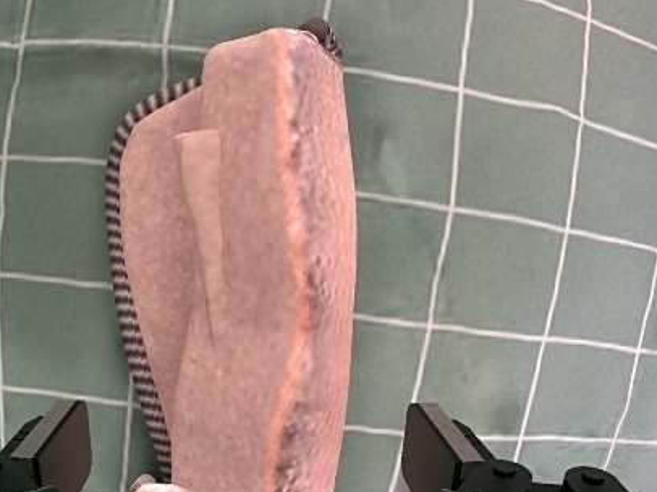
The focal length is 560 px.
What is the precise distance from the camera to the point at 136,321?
16.0cm

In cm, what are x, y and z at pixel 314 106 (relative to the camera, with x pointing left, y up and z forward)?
(0.3, 3.3, 12.7)

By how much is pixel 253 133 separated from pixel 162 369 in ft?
0.263

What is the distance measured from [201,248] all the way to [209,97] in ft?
0.124

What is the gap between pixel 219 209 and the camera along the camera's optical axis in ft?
0.435

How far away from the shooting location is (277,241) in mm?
124

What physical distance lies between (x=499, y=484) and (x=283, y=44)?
10.2 centimetres

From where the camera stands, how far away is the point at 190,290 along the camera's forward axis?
0.156 metres

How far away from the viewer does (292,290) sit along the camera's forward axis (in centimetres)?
12.4

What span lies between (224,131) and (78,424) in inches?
3.19

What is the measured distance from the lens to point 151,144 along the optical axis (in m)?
0.151

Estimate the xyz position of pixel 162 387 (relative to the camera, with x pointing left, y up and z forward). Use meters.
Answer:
(0.051, -0.044, 0.162)

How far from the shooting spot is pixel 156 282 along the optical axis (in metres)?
0.158

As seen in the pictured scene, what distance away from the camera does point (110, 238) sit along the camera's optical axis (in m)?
0.159

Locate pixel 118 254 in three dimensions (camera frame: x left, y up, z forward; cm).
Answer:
(6.3, -0.2, 15.9)

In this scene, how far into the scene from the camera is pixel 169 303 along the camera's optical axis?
158mm
